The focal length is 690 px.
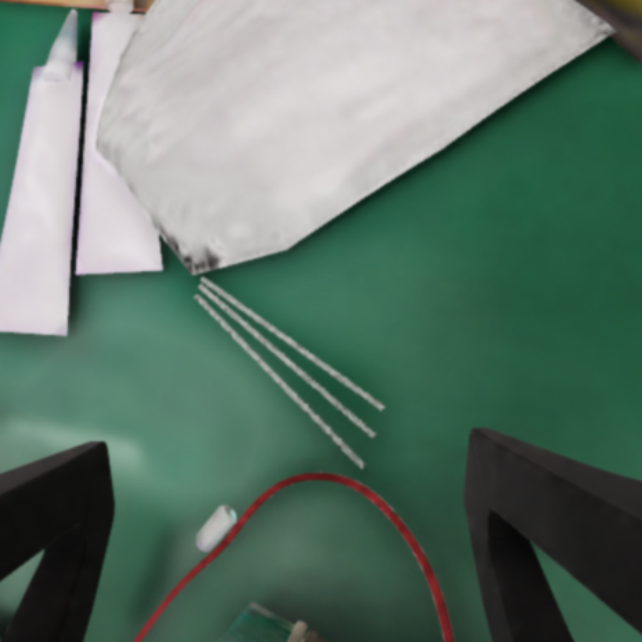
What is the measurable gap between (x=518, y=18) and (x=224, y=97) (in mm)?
109

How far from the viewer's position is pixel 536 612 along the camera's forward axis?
0.303ft

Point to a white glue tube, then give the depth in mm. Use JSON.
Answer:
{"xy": [29, 258], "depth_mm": 272}

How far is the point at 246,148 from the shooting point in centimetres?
24.1

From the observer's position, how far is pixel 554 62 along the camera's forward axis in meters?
0.246

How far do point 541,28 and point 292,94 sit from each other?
0.306 ft

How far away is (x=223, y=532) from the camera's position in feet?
0.784

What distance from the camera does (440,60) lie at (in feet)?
0.807

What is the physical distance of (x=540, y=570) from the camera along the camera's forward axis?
9.7 cm

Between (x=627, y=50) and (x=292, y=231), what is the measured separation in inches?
5.27

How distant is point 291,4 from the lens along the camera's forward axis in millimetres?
245

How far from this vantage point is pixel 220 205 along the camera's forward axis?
24.6cm

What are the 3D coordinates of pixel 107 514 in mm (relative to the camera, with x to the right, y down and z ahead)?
(-35, 32, 113)

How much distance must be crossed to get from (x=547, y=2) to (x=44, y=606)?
0.251 meters

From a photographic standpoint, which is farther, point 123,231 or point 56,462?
point 123,231

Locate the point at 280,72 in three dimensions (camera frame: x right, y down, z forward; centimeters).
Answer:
(-1.4, -8.5, 23.8)

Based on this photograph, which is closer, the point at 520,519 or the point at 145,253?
the point at 520,519

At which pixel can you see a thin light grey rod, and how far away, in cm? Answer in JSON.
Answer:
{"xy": [354, 418], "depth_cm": 23.9}

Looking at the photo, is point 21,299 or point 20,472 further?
point 21,299
